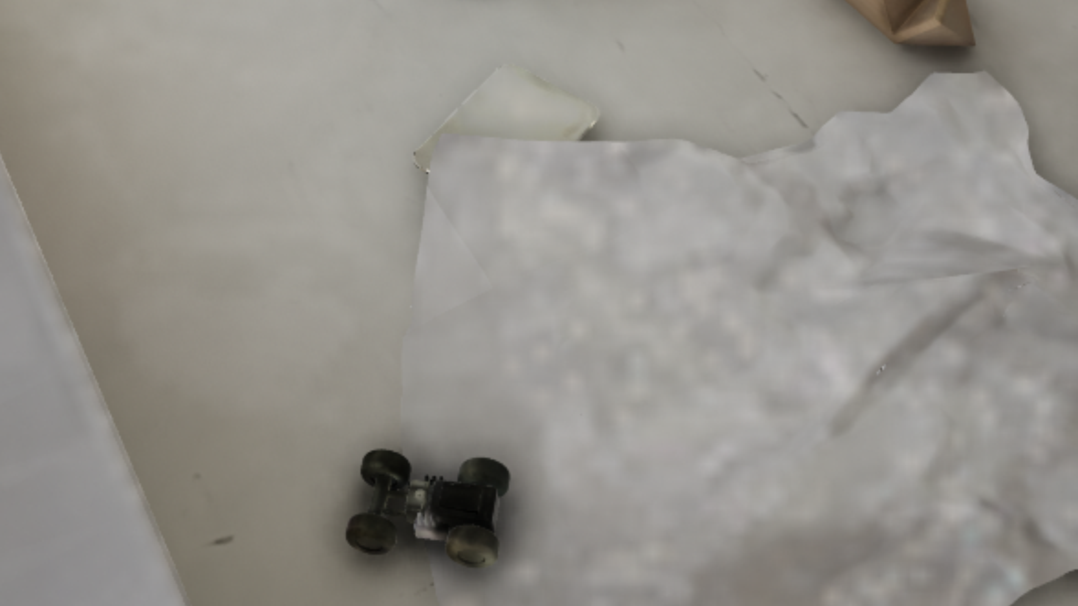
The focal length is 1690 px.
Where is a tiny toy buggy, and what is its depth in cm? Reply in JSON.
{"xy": [465, 506], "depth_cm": 41.5}
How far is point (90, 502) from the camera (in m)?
0.354
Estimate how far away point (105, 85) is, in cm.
53.6
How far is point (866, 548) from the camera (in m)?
0.414
